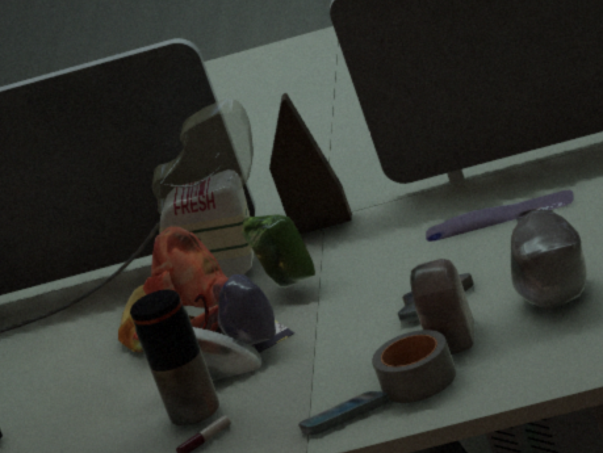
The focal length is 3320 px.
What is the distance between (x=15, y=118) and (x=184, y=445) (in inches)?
27.17

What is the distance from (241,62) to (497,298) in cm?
115.1

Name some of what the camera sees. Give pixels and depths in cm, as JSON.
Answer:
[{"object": "cylindrical container", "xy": [184, 359], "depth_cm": 445.1}, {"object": "dark brown block", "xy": [319, 187], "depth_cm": 487.1}]

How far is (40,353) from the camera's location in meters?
4.83

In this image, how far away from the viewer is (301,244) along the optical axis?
4.71 metres

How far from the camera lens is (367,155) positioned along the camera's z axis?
5082mm

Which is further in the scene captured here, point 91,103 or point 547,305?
point 91,103

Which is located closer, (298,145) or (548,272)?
(548,272)

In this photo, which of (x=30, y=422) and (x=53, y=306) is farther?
(x=53, y=306)

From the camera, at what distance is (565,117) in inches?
190.71

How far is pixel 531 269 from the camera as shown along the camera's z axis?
4.41 m

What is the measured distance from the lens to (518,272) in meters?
4.44

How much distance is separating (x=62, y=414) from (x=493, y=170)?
2.467 ft

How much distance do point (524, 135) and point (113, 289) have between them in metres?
0.65

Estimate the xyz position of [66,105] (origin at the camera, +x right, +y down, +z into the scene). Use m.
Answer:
(-0.344, -0.177, 4.858)

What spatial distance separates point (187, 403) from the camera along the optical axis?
4.47 meters

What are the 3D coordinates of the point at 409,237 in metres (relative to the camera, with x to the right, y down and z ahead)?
(0.155, 0.015, 4.791)

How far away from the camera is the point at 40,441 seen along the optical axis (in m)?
4.59
